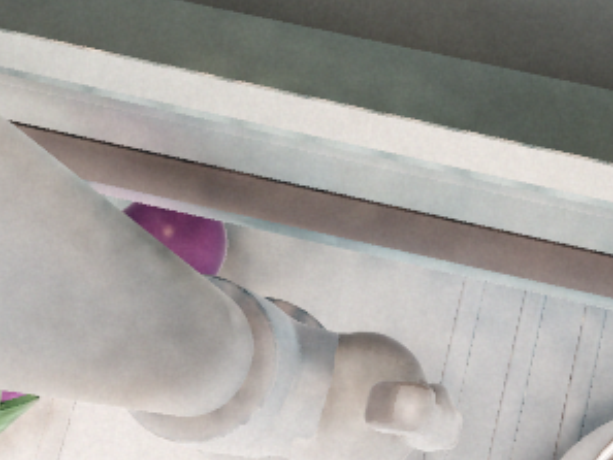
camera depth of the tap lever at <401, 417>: 13.8 centimeters
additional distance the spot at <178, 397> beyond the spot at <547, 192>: 6.0 centimeters
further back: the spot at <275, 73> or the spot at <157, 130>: the spot at <275, 73>
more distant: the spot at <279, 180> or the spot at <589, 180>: the spot at <279, 180>
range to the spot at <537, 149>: 8.1 centimeters
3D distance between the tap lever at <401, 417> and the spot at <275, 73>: 8.5 centimeters
